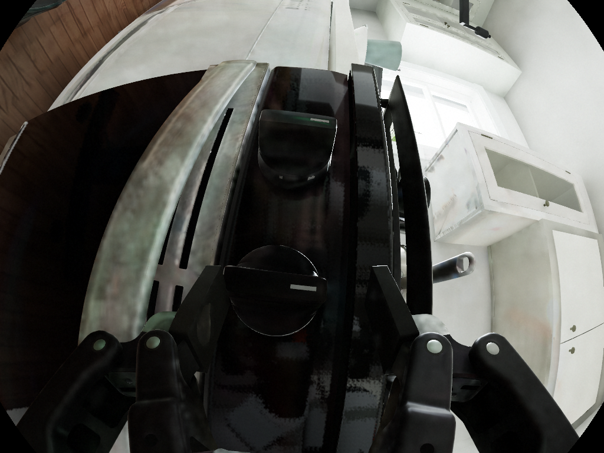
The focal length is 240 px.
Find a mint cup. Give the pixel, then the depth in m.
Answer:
(379,49), 0.453 m

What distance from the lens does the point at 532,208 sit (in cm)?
59.0

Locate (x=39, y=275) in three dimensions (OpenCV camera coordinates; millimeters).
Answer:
(-261, 48, 132)

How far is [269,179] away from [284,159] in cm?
1.9

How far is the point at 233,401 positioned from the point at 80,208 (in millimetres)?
211

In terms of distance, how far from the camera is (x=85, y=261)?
140 mm

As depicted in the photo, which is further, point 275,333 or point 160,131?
point 160,131

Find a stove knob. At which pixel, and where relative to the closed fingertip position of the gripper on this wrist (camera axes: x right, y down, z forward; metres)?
(258, 299), offset (-0.018, 0.012, 0.007)

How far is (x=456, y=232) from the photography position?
76.9 centimetres

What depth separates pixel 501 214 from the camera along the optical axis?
589 millimetres

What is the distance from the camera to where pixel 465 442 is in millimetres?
561

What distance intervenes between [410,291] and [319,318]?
7.3 cm

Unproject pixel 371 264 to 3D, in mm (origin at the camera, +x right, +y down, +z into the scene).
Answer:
(41, 22, 137)

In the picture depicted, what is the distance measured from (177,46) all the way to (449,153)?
960 mm

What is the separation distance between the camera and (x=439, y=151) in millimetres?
870

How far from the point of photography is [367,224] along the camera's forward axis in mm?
145

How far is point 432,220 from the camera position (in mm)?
924

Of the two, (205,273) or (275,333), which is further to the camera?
(275,333)

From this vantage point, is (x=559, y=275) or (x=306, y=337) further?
(x=559, y=275)

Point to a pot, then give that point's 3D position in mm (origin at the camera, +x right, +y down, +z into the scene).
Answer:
(441, 272), at (187, 61, 282)
